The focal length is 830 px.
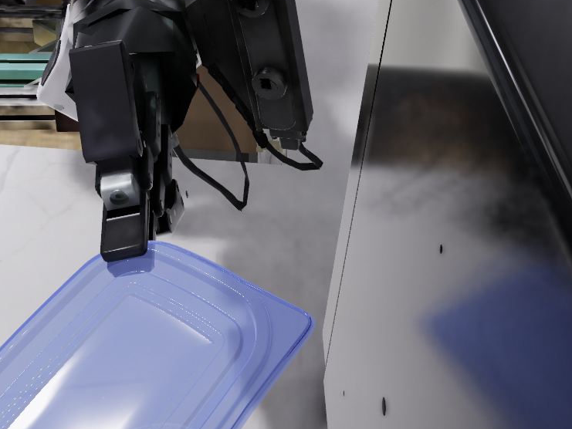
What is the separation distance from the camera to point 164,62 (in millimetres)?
482

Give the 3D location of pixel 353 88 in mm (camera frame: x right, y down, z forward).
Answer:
(66, -124, 814)

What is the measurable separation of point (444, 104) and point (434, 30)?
0.103 ft

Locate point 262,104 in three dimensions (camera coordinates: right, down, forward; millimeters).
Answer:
(-16, -73, 547)

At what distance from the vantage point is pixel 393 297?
324 millimetres

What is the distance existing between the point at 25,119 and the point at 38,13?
0.694ft

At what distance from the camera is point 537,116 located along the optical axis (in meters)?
0.192

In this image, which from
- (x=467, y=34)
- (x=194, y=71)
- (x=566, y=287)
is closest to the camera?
(x=566, y=287)

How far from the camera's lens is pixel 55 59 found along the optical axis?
537 mm

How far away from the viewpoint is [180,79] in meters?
0.488

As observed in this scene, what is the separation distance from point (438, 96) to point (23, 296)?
1.286ft

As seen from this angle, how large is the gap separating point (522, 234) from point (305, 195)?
0.495 metres

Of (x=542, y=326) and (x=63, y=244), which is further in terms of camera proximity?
(x=63, y=244)

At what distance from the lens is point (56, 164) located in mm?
681

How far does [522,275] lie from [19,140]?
904 millimetres

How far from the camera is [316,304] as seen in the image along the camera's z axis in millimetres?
592

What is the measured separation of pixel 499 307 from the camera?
0.202 meters

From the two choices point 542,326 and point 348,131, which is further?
point 348,131

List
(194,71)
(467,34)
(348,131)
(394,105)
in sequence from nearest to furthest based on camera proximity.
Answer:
1. (467,34)
2. (394,105)
3. (194,71)
4. (348,131)

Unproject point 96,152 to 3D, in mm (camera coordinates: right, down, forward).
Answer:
(-92, -30, 406)

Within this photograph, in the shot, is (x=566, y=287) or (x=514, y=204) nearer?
(x=566, y=287)

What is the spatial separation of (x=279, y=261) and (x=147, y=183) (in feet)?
0.718

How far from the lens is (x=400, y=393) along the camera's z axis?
30.6 cm
